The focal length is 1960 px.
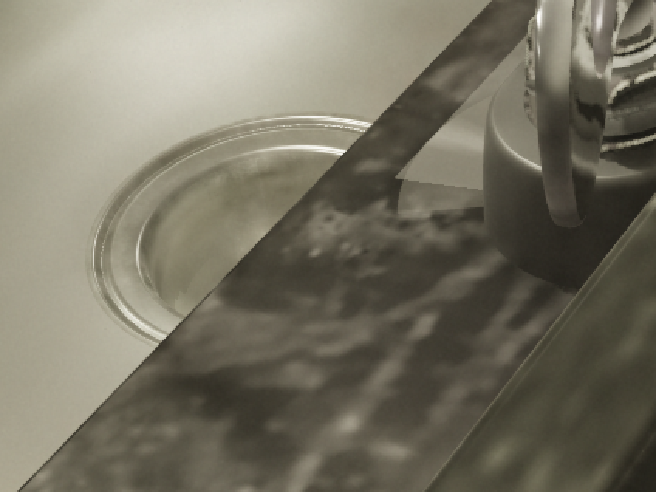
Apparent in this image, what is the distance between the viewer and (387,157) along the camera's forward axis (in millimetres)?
397

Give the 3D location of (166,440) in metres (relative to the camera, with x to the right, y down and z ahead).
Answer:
(-0.028, 0.034, 0.344)

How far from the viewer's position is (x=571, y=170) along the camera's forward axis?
25.1 cm

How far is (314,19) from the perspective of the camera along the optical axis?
704mm

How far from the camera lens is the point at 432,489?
0.629 ft

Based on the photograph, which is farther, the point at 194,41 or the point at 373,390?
the point at 194,41

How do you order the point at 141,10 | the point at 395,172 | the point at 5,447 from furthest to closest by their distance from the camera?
the point at 141,10 > the point at 5,447 > the point at 395,172

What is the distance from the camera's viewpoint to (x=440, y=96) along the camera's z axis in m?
0.411

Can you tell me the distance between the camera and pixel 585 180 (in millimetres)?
275

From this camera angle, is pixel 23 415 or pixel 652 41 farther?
pixel 23 415

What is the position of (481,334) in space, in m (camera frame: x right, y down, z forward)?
(0.028, 0.016, 0.354)

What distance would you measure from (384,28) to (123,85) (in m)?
0.095

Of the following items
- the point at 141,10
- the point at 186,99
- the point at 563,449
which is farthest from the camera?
the point at 141,10

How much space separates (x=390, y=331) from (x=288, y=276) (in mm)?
26

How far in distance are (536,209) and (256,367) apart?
58mm

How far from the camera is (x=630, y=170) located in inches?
13.62

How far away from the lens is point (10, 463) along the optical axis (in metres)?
0.553

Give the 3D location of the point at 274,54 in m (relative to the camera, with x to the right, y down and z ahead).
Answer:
(-0.019, -0.068, 0.692)

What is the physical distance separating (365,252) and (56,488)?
77 millimetres

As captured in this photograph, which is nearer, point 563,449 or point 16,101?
point 563,449

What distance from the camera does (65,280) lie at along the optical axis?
2.012 ft

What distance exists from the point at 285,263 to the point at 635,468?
187 mm

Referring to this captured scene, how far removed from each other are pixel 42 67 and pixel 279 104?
92mm
